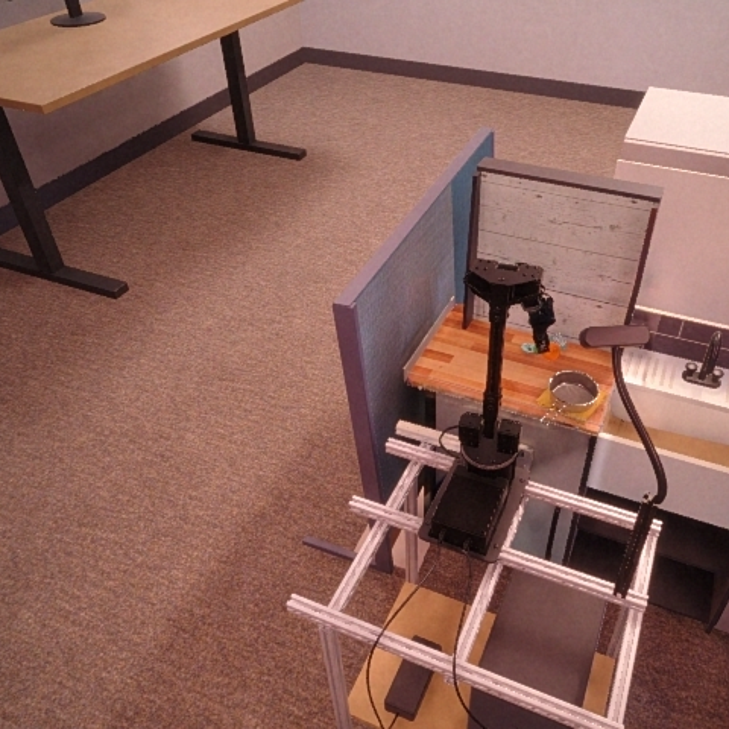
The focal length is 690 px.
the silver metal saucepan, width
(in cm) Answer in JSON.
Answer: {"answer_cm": 9}
